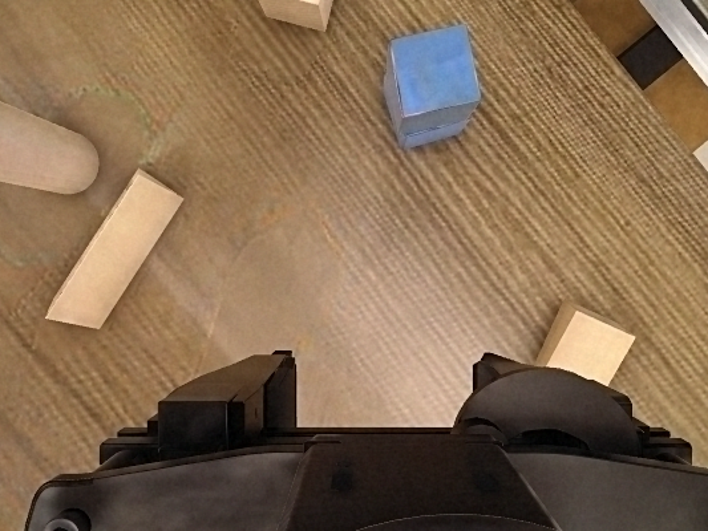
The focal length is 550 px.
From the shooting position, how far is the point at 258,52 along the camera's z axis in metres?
0.259

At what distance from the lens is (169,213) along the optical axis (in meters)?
0.259

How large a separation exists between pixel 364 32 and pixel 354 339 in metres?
0.145

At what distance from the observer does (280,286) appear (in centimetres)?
26.2

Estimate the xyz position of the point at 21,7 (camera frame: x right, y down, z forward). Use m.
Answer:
(-0.156, -0.121, 0.261)

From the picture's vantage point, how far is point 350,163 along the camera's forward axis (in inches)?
10.22

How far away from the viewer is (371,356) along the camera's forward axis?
0.261m

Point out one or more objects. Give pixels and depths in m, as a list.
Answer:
- tall wooden cylinder (27, 146): 0.207 m
- blue block (423, 97): 0.199 m
- blue wooden cube (454, 128): 0.239 m
- wooden triangular prism (114, 246): 0.247 m

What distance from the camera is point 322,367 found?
0.262 metres

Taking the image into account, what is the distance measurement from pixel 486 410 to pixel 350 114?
7.88 inches

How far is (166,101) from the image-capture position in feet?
0.856

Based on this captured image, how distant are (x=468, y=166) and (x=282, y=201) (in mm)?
89

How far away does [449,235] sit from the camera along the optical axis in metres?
0.259

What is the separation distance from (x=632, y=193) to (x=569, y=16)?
8.8cm

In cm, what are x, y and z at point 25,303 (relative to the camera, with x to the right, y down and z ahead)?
(-15.6, 1.8, 26.4)
